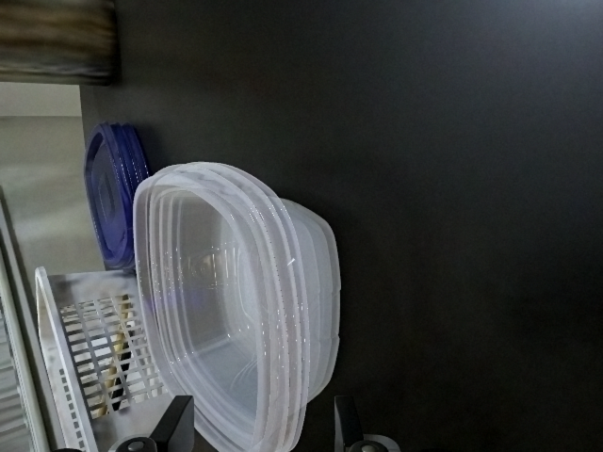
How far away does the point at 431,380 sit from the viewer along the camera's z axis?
22.3 centimetres

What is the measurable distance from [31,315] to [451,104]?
3.947ft

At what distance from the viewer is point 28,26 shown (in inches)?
18.45

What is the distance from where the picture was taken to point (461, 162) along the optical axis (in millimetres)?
192

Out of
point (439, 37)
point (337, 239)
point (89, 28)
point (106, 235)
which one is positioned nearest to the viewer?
point (439, 37)

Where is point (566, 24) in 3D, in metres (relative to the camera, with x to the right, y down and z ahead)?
(0.093, -0.071, 0.152)

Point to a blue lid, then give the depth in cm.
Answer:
(100, 176), 57.0 cm

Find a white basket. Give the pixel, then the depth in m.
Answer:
(60, 290), 0.547 m

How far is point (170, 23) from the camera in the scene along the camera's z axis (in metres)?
0.41

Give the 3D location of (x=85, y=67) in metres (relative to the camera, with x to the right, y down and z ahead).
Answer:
(-0.262, -0.192, 0.526)

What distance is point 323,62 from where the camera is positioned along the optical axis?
25.1cm

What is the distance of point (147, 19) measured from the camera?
1.466 feet

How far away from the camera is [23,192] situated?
149.1 cm

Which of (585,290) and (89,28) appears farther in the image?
(89,28)

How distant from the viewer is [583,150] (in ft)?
0.50

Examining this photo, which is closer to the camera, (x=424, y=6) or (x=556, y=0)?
(x=556, y=0)

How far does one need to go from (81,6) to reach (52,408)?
2.687 ft

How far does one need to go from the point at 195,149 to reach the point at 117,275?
286 mm

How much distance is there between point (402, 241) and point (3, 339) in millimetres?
1216
